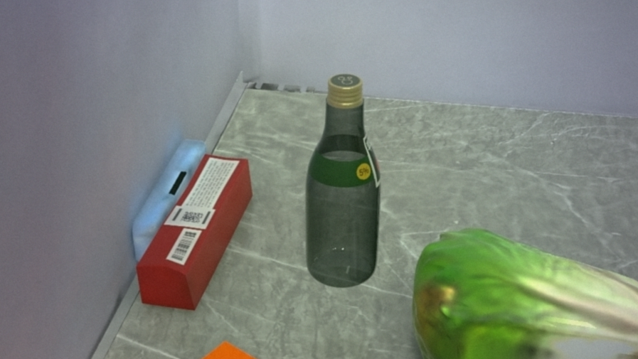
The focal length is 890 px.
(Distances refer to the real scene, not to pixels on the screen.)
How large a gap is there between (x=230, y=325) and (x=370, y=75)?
20.89 inches

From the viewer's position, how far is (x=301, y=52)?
46.53 inches

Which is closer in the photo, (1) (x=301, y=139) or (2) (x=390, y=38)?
(1) (x=301, y=139)

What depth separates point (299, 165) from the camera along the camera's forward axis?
38.05 inches

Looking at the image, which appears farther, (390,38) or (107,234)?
(390,38)

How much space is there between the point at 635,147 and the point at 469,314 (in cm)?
47.9

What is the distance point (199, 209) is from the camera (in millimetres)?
814

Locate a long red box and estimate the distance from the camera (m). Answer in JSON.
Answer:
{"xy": [160, 273], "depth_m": 0.747}

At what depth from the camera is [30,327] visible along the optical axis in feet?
2.020

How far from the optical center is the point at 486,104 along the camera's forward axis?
1.124 metres

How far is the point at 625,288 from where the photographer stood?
629 mm

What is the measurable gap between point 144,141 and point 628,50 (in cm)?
63.4

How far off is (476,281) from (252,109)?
0.509 meters

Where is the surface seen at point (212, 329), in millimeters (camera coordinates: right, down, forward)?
(-89, 125, 739)

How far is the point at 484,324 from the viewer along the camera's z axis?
615 mm

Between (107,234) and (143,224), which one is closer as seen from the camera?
(107,234)

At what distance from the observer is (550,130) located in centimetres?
103.8

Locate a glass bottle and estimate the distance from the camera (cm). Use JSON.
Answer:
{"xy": [346, 241], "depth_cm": 75.2}

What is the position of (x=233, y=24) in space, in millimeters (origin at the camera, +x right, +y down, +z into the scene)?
(-109, -199, 1140)

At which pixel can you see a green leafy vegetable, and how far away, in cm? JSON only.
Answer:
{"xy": [503, 303], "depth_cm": 61.8}
